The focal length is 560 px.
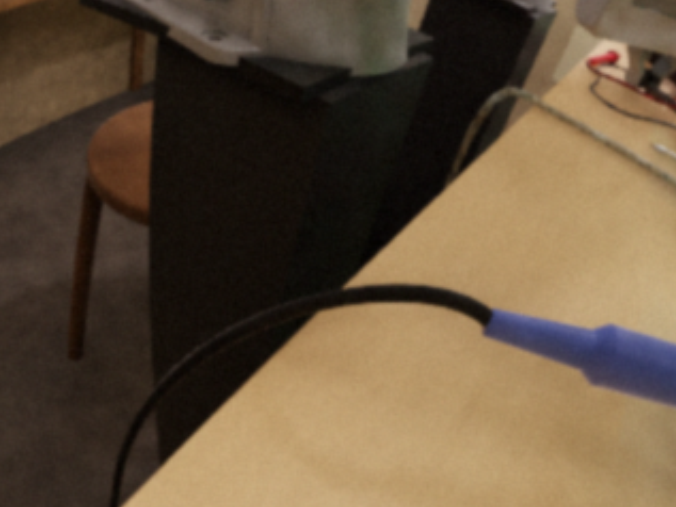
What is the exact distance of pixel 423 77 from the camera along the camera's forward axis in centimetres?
40.6

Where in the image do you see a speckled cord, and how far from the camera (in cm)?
(598,135), 36.0 cm

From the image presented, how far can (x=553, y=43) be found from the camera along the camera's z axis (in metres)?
1.042

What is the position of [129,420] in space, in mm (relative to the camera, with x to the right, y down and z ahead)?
(-384, 297, 942)

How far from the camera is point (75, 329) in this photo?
944mm

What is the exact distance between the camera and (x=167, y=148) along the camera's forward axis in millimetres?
394

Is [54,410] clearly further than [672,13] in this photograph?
Yes

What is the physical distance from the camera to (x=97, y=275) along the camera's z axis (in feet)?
3.855

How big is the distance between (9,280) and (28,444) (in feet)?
1.367

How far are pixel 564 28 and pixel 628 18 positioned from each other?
0.688 meters

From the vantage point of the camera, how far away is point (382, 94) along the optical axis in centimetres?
35.8

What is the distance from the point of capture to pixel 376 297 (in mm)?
145

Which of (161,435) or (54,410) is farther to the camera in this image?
(54,410)

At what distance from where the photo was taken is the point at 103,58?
1.624 meters

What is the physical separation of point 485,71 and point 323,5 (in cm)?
46.2

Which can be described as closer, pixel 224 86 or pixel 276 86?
pixel 276 86

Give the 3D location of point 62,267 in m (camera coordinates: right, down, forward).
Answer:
(-0.622, 0.020, 1.169)

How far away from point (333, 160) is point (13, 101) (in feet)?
4.788
